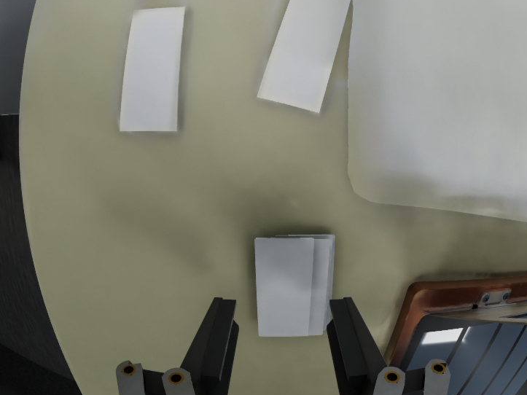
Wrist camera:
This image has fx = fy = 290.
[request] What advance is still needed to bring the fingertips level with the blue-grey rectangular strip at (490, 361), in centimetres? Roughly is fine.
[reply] around 2 cm
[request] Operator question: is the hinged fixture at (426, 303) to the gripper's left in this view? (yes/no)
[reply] no
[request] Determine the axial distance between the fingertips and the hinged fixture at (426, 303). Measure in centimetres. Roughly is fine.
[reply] around 2 cm
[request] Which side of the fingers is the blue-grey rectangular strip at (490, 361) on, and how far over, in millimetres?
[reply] 211 mm to the right
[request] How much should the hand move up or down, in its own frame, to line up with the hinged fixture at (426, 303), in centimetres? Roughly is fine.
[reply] 2 cm down
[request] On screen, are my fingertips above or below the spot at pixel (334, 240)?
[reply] below
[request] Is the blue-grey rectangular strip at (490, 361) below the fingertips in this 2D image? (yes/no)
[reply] yes
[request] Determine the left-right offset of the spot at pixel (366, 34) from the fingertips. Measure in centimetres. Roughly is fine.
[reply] 5 cm to the right
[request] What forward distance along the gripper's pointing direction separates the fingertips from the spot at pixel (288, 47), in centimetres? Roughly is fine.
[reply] around 3 cm
